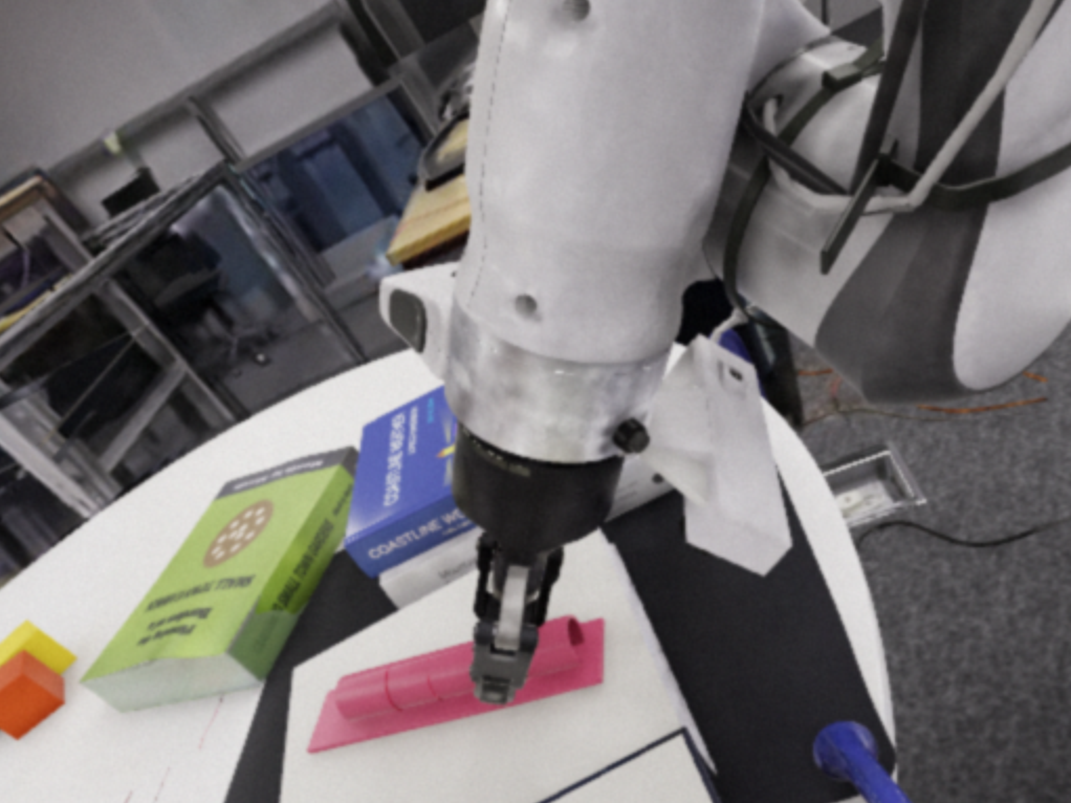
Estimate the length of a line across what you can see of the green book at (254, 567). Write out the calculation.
Real span ≈ 28.3 cm
Endpoints: (153, 706), (344, 446)
Span in pixels = √((344 - 153)² + (706 - 446)²) = 323 px
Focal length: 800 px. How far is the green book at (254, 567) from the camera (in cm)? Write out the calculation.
Distance = focal length · real span / span in pixels = 800 · 28.3 / 323 = 70.1 cm
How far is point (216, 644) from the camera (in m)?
0.624
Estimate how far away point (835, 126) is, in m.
0.254
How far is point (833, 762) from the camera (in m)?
0.378
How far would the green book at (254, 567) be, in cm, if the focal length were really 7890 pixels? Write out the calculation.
Distance = focal length · real span / span in pixels = 7890 · 28.3 / 323 = 691.3 cm
